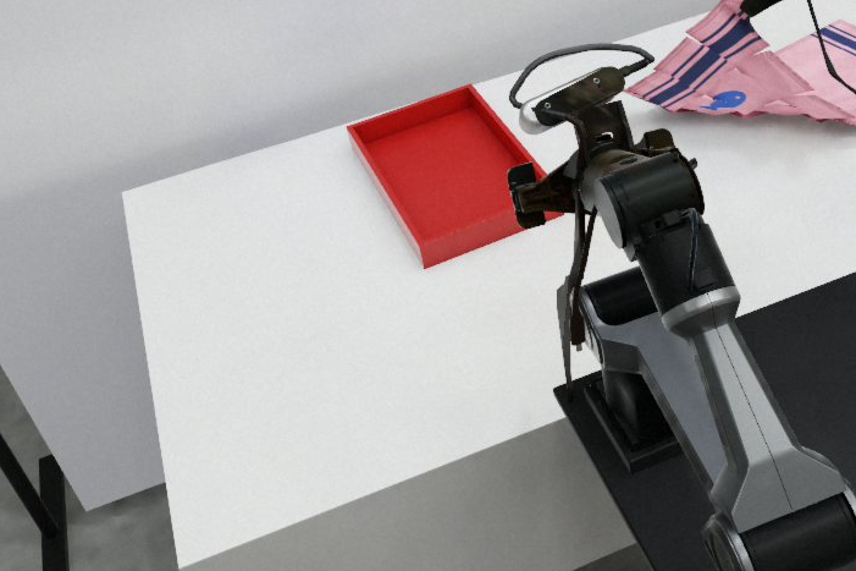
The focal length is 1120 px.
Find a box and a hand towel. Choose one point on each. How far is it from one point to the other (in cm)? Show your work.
Box: pixel (457, 153), depth ≈ 158.8 cm
Hand towel: pixel (678, 88), depth ≈ 149.2 cm
Difference in the image plane ≈ 31.3 cm
Depth difference = 158.8 - 149.2 = 9.6 cm
Distance = √(difference in the image plane² + depth difference²) = √(31.3² + 9.6²) = 32.7 cm
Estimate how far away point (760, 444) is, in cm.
73.8
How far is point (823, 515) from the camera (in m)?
0.736
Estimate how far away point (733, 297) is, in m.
0.766
